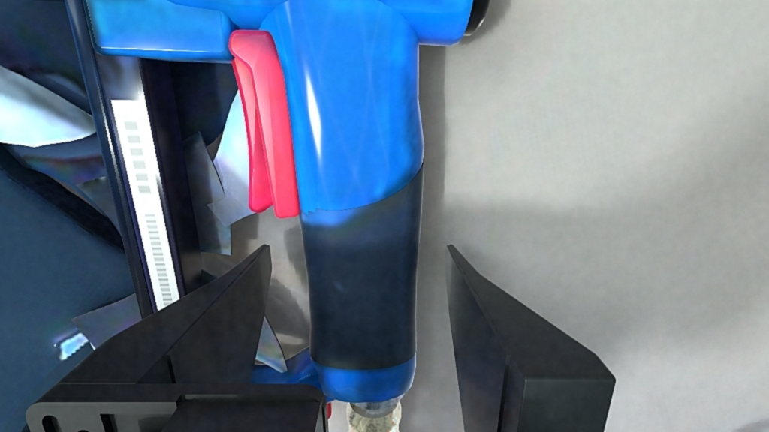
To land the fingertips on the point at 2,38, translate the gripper 133 millimeters left, 86 millimeters up and 10 millimeters forward.
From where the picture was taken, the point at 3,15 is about 137 millimeters away.
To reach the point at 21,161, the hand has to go left.
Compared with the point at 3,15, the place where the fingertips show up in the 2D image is lower.
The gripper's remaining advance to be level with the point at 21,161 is 7 millimeters.
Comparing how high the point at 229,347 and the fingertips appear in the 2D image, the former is lower.
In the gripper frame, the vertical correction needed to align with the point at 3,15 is 94 millimeters up.
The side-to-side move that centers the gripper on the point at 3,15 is 130 millimeters left.
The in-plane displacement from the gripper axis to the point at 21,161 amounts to 137 millimeters left and 40 millimeters up.
